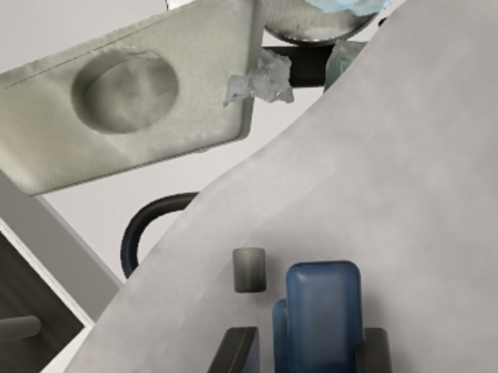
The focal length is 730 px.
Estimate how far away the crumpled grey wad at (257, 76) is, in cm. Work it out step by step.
Actual size: about 1.6 cm
Edges: (228, 78), (289, 74)
Size in the image = sqrt((289 - 228)^2 + (78 - 74)^2) = 61 px
Distance from the camera = focal length * actual size / size in the image = 730 * 1.6 / 61 = 19.1 cm
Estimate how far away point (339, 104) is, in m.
0.162
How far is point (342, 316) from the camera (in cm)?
13.2
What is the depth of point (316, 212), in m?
0.162
